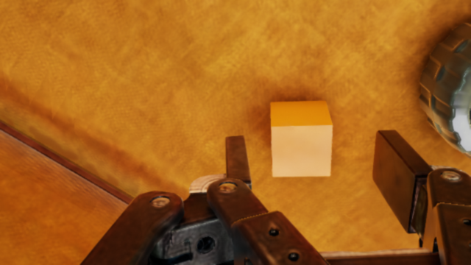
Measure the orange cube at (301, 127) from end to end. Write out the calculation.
Real span ≈ 3.4 cm
Endpoints: (301, 101), (302, 176)
Apparent span = √((302 − 301)² + (176 − 101)²) = 75 px
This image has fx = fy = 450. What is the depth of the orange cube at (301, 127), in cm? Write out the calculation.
Depth = focal length × real span ÷ apparent span = 450 × 3.4 ÷ 75 = 20.4 cm
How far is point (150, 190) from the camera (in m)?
0.244
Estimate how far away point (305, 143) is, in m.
0.187
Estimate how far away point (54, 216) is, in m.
0.176
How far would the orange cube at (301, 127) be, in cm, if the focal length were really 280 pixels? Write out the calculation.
Depth = focal length × real span ÷ apparent span = 280 × 3.4 ÷ 75 = 12.7 cm
